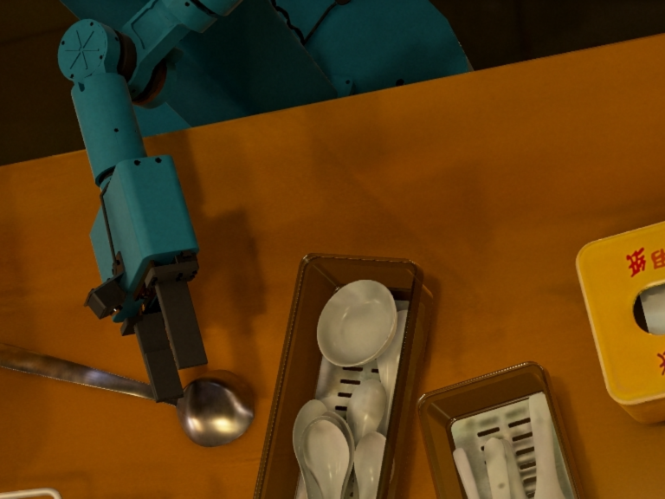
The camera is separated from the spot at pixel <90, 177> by 1.29 m.
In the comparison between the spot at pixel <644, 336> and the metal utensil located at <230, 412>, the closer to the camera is the spot at pixel <644, 336>.
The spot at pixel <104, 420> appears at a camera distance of 1.19 m.
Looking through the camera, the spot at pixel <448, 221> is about 1.14 m away.
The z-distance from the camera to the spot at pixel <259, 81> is 1.61 m.
